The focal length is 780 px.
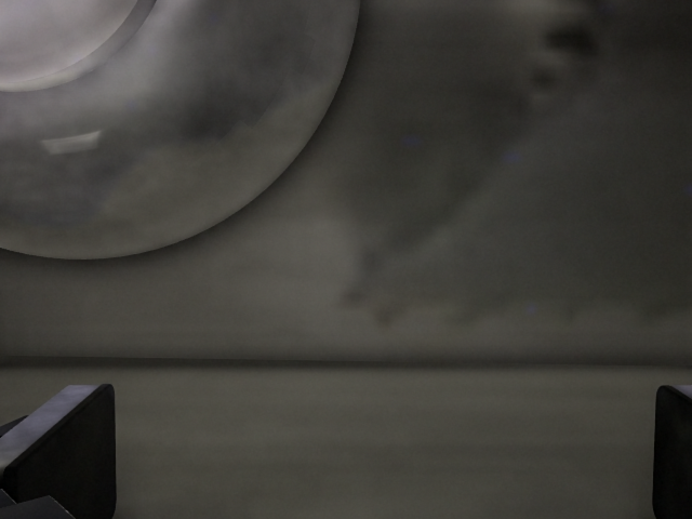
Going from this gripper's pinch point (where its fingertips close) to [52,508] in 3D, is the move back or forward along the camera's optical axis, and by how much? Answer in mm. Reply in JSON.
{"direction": "back", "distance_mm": 76}

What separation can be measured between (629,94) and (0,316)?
0.189 meters

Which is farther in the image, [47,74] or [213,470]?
[47,74]

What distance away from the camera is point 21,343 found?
22.5 centimetres

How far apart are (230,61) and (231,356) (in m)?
0.086

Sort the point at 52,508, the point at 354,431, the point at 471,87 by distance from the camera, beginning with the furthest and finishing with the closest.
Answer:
the point at 471,87, the point at 354,431, the point at 52,508

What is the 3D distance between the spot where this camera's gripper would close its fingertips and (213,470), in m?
0.033

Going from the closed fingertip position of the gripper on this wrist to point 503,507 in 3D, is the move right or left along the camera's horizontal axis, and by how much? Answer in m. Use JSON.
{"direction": "right", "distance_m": 0.020}

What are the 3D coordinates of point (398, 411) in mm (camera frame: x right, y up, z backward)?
(12, -35, -182)

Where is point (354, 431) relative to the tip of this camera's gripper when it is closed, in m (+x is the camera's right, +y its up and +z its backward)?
(-0.004, -0.008, -0.030)

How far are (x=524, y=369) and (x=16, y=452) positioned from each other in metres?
0.158

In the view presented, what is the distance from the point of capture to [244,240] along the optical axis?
22.2cm

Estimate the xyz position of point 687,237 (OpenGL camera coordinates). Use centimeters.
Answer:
(9.7, 0.6, -22.1)

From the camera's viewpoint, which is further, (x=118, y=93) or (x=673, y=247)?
(x=673, y=247)

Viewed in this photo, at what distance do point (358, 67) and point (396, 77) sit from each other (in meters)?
0.011

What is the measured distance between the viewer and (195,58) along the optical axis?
0.586 ft

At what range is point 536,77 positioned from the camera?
0.217 m

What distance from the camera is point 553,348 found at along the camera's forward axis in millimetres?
225

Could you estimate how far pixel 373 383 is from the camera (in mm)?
206

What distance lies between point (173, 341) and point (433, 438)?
3.65 inches

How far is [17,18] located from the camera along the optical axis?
0.169 metres

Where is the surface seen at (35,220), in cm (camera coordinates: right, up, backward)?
(-7.8, 1.0, -19.5)

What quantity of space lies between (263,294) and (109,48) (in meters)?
0.082

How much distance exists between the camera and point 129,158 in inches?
7.27

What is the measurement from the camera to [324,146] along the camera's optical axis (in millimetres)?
219

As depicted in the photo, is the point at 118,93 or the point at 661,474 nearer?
the point at 661,474

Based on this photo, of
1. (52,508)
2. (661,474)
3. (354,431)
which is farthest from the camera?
(354,431)
